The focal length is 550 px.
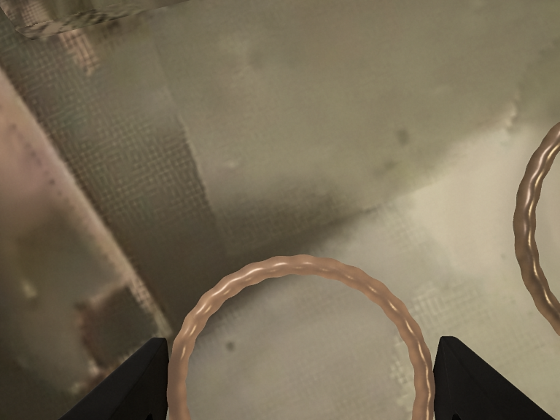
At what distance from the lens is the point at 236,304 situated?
0.133 m

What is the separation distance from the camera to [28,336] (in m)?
0.137

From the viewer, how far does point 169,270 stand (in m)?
0.134

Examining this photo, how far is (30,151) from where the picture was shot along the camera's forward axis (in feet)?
0.450

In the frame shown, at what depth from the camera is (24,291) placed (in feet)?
0.449

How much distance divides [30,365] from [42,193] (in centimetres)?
4.3

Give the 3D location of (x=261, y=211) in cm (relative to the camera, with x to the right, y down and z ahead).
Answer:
(-0.4, 0.0, 13.3)

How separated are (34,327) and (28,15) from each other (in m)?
0.074

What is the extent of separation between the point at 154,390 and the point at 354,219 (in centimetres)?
5.9

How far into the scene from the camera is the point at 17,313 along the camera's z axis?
0.449ft

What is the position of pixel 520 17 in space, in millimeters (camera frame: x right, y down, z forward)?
(56, -45, 128)

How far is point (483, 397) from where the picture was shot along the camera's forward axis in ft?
0.281

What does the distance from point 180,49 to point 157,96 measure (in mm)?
13

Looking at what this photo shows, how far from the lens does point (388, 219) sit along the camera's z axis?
13.0cm

